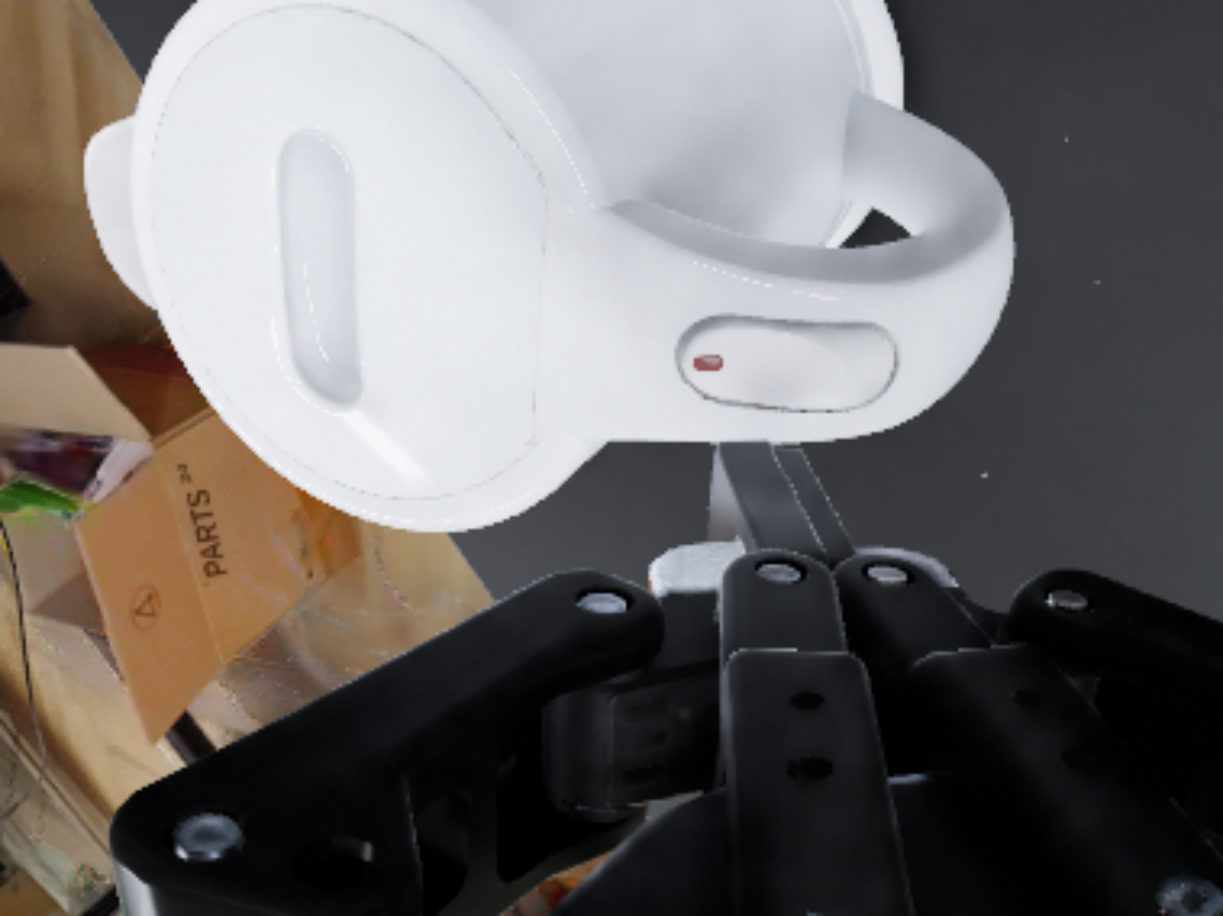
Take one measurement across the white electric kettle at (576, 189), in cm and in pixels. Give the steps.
True size ~ 18.9 cm
Edges: (142, 298), (898, 109)
Size in pixels = sqrt((898 - 142)**2 + (298 - 109)**2) = 779 px
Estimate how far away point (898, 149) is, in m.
0.291
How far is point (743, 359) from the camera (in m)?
0.212
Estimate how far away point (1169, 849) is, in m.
0.075
